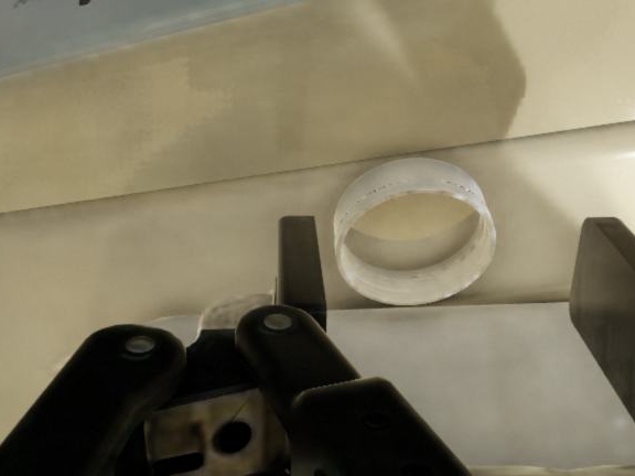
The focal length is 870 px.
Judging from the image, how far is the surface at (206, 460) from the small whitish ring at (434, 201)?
~9.0 cm
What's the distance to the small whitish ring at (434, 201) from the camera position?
~18.8 cm
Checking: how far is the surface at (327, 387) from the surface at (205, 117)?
~8.8 cm
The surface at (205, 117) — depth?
~17.3 cm
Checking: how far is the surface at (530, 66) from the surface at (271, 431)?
~9.1 cm
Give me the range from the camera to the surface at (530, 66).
~17.0 cm
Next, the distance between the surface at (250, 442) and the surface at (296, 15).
~8.2 cm
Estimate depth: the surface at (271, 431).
~12.0 cm
